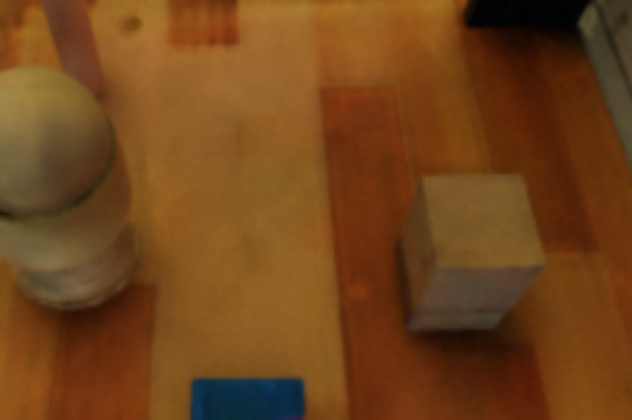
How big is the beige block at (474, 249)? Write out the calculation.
Physical size: about 3.9 cm
Edges: (468, 174), (479, 308)
Apparent size = sqrt((479 - 468)^2 + (308 - 174)^2) = 134 px
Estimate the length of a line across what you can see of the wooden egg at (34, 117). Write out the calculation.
Physical size: about 3.7 cm
Edges: (34, 66), (34, 214)
Apparent size = 214 - 66 = 148 px
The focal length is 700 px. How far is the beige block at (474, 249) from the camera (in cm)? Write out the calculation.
Distance from the camera = focal length * physical size / apparent size = 700 * 3.9 / 134 = 20.4 cm
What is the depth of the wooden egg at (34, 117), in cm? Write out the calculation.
Distance from the camera = focal length * physical size / apparent size = 700 * 3.7 / 148 = 17.5 cm
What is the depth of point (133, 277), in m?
0.233
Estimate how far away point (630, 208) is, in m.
0.245
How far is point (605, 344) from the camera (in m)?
0.220
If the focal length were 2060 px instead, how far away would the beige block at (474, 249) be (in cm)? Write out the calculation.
Distance from the camera = focal length * physical size / apparent size = 2060 * 3.9 / 134 = 60.0 cm
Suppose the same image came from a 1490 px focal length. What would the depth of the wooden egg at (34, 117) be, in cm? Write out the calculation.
Distance from the camera = focal length * physical size / apparent size = 1490 * 3.7 / 148 = 37.2 cm
